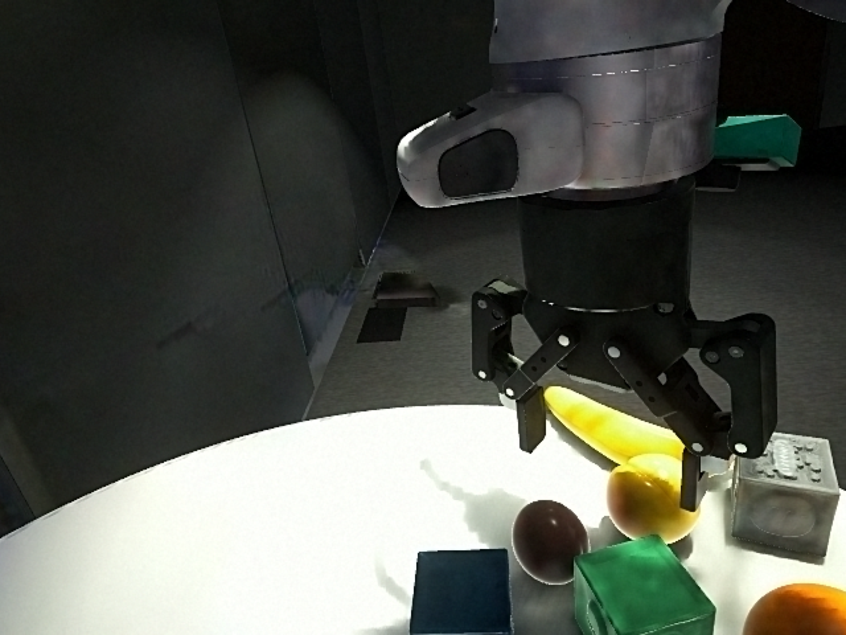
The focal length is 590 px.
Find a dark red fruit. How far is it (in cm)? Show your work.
Location: (545, 547)
Edges: (529, 573), (568, 508)
Size in the image = sqrt((568 - 529)**2 + (573 - 508)**2) = 76 px
Real size ~ 4.9 cm
Distance from the camera = focal length * real size / size in the image = 590 * 4.9 / 76 = 38.0 cm
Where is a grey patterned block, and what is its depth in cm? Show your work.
Location: (804, 474)
Edges: (772, 544), (796, 435)
Size in the image = sqrt((796 - 772)**2 + (544 - 435)**2) = 112 px
Real size ~ 7.6 cm
Distance from the camera = focal length * real size / size in the image = 590 * 7.6 / 112 = 40.0 cm
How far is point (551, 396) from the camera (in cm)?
54.9
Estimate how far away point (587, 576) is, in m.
0.331
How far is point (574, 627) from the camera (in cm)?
36.3
